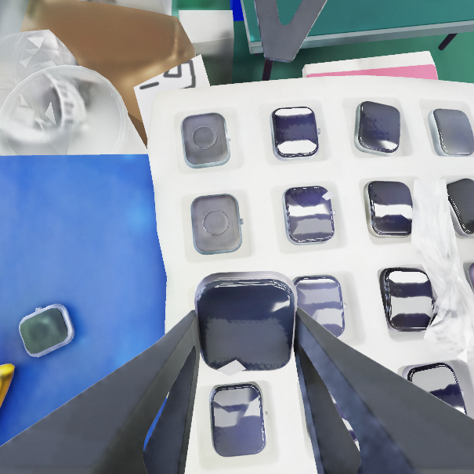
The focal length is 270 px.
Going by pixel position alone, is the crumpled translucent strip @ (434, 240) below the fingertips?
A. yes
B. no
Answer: B
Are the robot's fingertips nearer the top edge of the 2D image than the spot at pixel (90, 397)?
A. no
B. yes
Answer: B
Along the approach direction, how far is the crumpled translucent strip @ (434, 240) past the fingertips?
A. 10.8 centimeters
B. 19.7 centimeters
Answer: A
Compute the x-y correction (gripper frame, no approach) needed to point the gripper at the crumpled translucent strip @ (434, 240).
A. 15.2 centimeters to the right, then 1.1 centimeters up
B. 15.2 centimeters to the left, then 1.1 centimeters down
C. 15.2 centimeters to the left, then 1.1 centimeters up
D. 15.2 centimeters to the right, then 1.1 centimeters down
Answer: D
